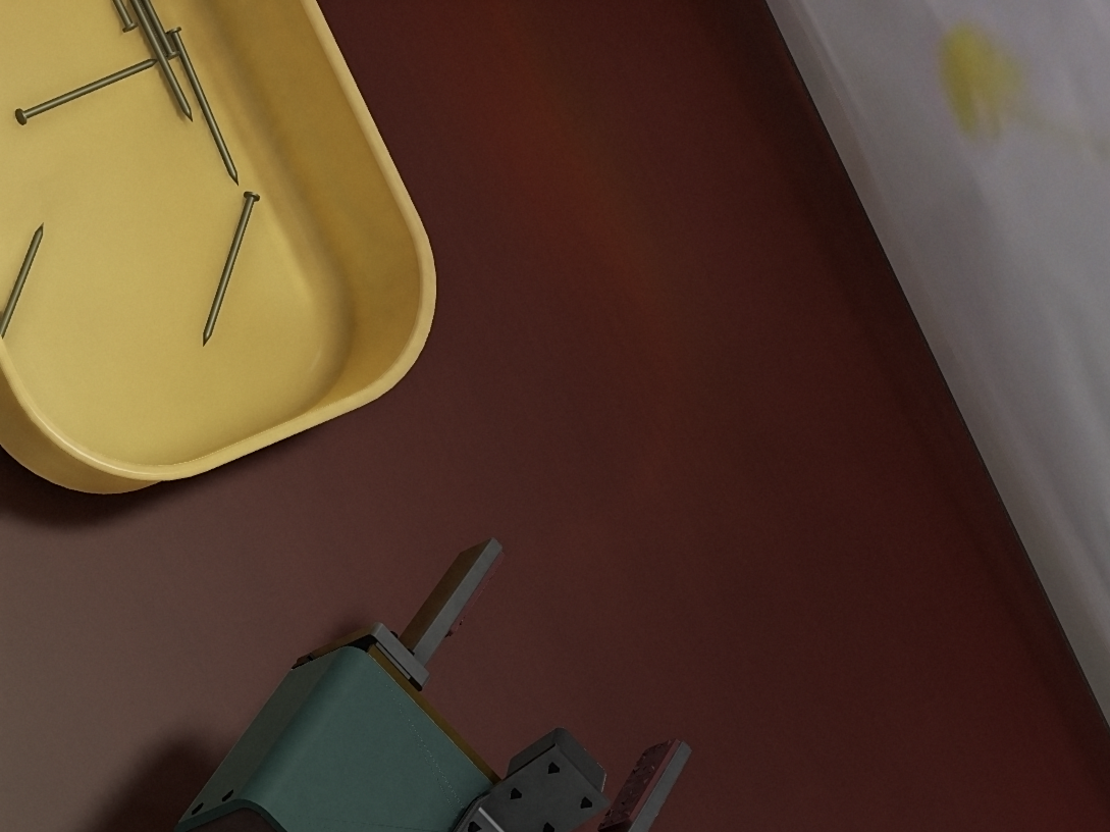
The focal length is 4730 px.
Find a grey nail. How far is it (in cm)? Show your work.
Location: (241, 229)
Edges: (210, 336), (252, 192)
Size in the image = sqrt((252 - 210)^2 + (336 - 192)^2) = 150 px
Real size: about 5.5 cm
Distance = focal length * real size / size in the image = 4730 * 5.5 / 150 = 173.4 cm
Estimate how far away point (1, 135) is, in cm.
163.2
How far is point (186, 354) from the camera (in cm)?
164.2
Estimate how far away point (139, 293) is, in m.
1.640
